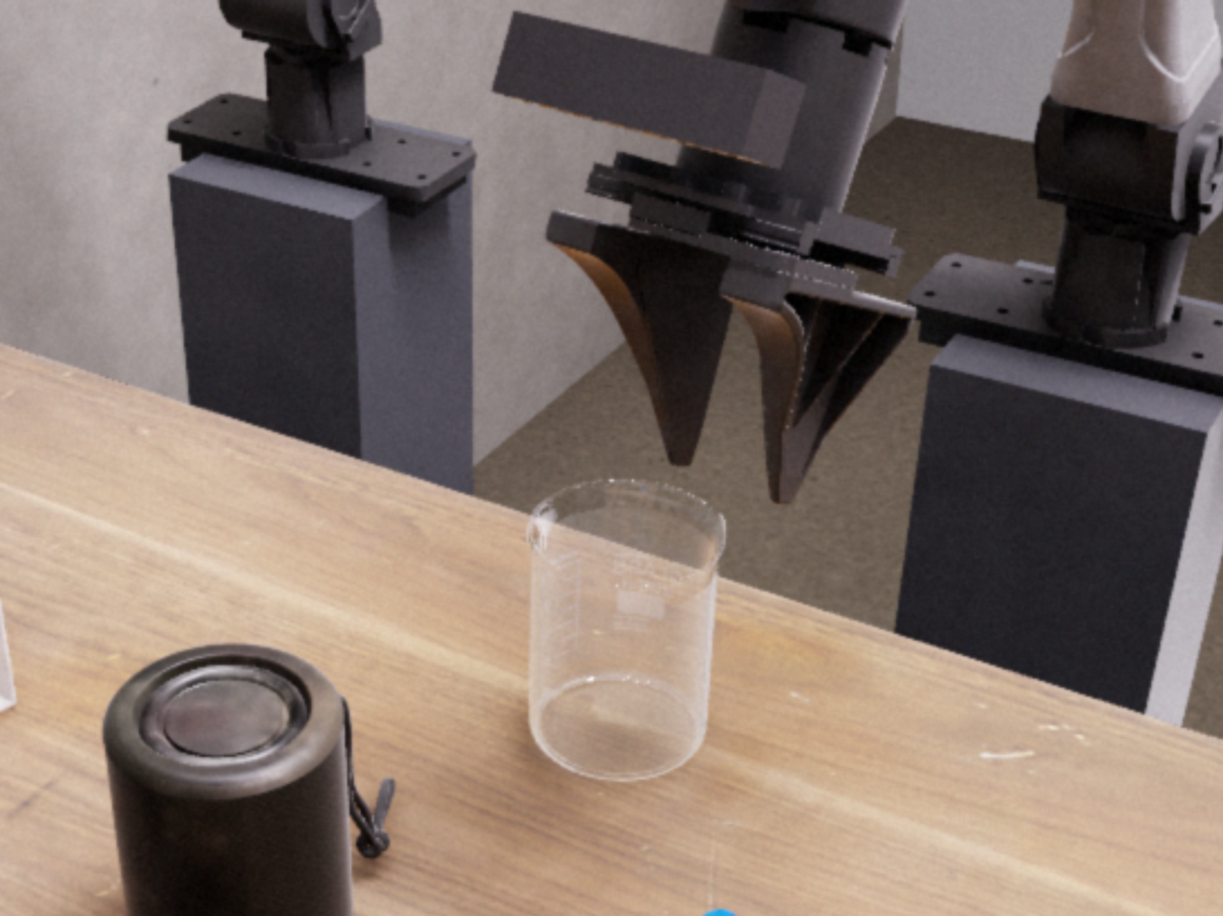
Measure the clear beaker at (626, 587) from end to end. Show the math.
True size ≈ 11.6 cm
Endpoints: (626, 479), (626, 778)
Size in pixels = 778 − 479 = 299 px
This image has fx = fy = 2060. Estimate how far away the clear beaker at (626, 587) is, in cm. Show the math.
Distance = focal length × true size ÷ size in pixels = 2060 × 11.6 ÷ 299 = 79.9 cm
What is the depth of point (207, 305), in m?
1.34
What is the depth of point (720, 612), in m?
0.89
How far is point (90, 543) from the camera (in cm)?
95.1
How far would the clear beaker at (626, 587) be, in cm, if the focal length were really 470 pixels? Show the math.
Distance = focal length × true size ÷ size in pixels = 470 × 11.6 ÷ 299 = 18.2 cm
